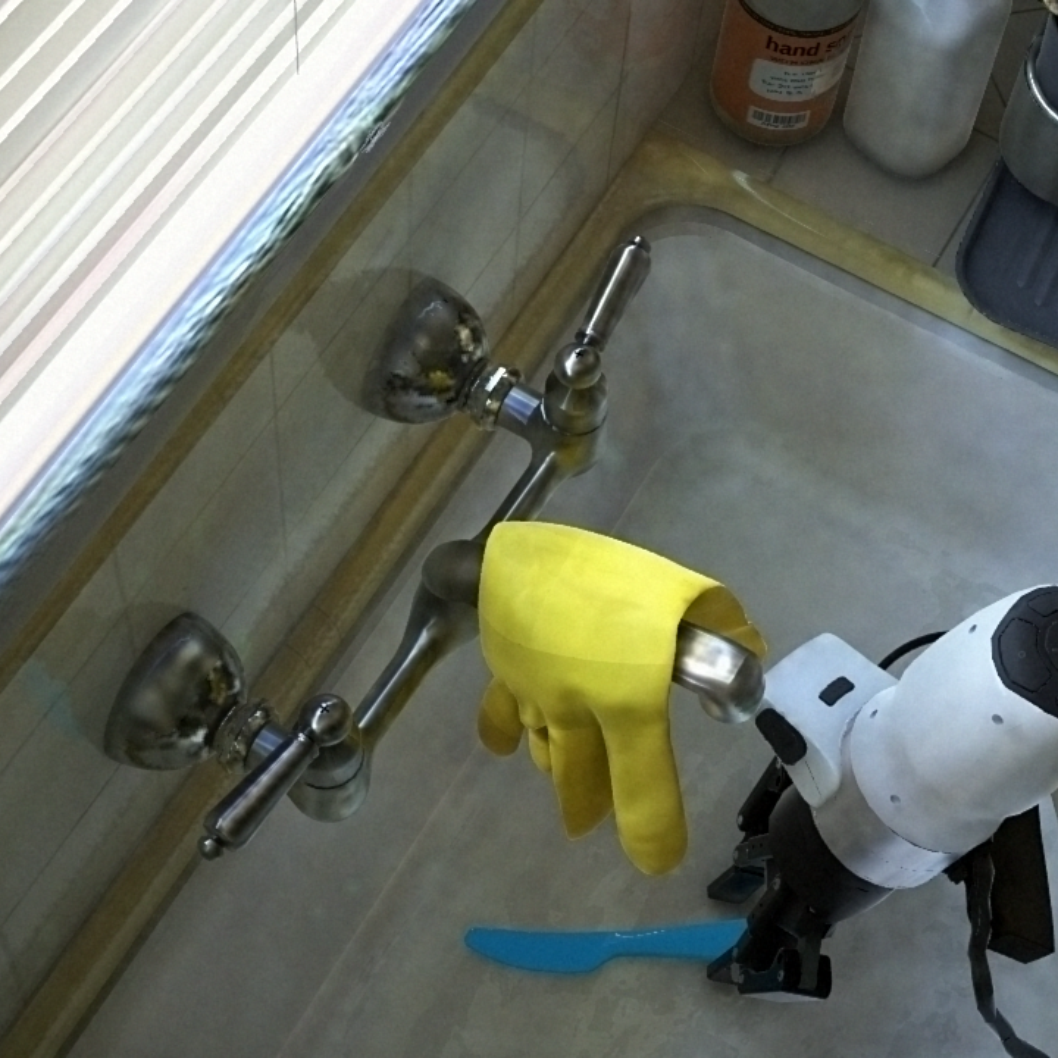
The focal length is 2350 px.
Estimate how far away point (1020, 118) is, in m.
1.28
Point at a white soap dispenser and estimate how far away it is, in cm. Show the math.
Location: (945, 47)
Endpoints: (855, 65), (983, 95)
Apparent size = √((983 − 855)² + (95 − 65)²) = 131 px
True size ≈ 7.5 cm
Depth = focal length × true size / apparent size = 2350 × 7.5 / 131 = 134.5 cm
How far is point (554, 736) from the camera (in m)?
1.01
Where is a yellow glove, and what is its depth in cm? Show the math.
Location: (597, 656)
Endpoints: (553, 778), (646, 549)
Apparent size = √((646 − 553)² + (778 − 549)²) = 247 px
True size ≈ 11.0 cm
Depth = focal length × true size / apparent size = 2350 × 11.0 / 247 = 104.7 cm
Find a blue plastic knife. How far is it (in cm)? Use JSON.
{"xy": [579, 952], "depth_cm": 128.9}
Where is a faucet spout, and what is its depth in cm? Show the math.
Location: (733, 670)
Endpoints: (701, 706), (730, 639)
Apparent size = √((730 − 701)² + (706 − 639)²) = 73 px
True size ≈ 3.1 cm
Depth = focal length × true size / apparent size = 2350 × 3.1 / 73 = 99.8 cm
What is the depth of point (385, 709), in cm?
101.7
